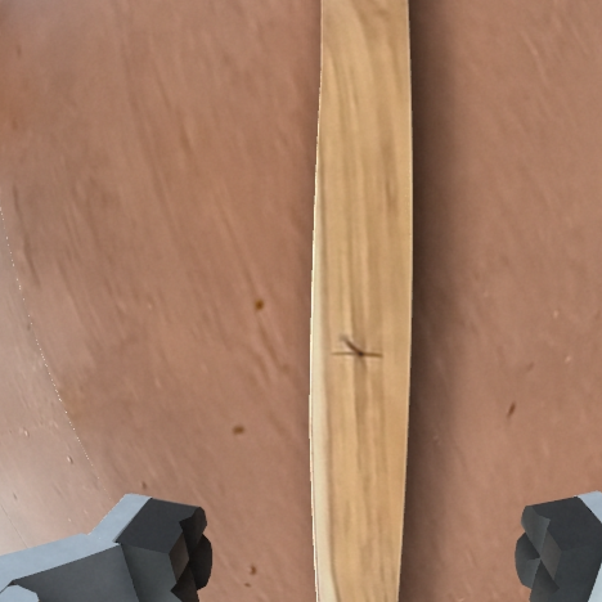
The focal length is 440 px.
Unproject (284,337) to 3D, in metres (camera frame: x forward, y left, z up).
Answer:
(0.137, 0.005, -0.011)

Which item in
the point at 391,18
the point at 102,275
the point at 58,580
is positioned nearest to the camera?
the point at 58,580

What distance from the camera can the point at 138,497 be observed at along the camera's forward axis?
0.07 meters

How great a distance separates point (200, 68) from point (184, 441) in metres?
0.12

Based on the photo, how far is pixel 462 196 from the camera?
0.12 metres

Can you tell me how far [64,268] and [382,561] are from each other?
147mm

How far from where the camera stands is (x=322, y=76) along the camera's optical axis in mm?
114

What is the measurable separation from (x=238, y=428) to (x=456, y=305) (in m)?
0.08

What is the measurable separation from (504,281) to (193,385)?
0.10 meters

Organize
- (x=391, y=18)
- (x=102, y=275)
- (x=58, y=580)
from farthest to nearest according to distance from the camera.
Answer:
(x=102, y=275) > (x=391, y=18) > (x=58, y=580)

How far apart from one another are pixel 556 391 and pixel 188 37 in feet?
0.57

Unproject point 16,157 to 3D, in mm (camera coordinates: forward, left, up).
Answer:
(140, 111, 49)

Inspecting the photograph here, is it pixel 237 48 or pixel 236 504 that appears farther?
pixel 236 504

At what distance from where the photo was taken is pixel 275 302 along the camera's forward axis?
13.6 centimetres

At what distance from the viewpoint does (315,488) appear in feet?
0.43

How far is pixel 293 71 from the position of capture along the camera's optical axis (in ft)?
0.41

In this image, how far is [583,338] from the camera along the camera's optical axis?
0.13 meters

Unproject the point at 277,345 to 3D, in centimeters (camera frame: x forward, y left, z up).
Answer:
(13.7, 0.7, -1.4)

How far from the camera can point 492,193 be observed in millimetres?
124

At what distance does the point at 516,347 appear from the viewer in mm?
130

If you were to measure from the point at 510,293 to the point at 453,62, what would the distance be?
0.08m

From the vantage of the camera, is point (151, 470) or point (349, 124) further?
point (151, 470)

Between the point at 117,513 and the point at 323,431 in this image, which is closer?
the point at 117,513
